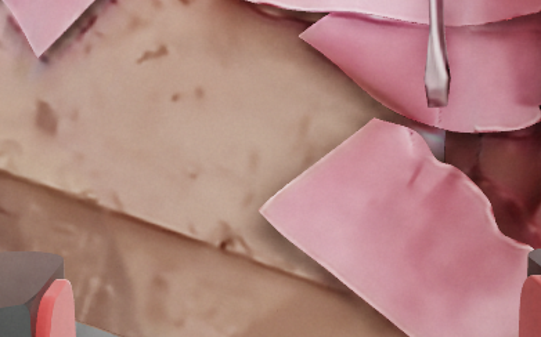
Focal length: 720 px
(1) Of point x=31, y=328 and the pink scrap near x=388, y=249, which sits deeper in the scene?
A. the pink scrap near x=388, y=249 B. point x=31, y=328
Solution: A.
(2) Where along the depth axis is point x=281, y=3, counting from the camera?
A. 124 millimetres B. 61 millimetres C. 252 millimetres
Solution: C.
(3) Point x=442, y=72 — depth?
A. 254 millimetres B. 125 millimetres
Solution: A.
(4) Guess how far point x=379, y=47 is from the lens.
A. 255 millimetres B. 128 millimetres C. 65 millimetres
Solution: A.
(5) Estimate the distance from the camera to point x=328, y=170.
A. 256 millimetres B. 136 millimetres
Solution: A.
(6) what is distance of point x=307, y=223 to the camera
A. 249 millimetres B. 120 millimetres
Solution: A.
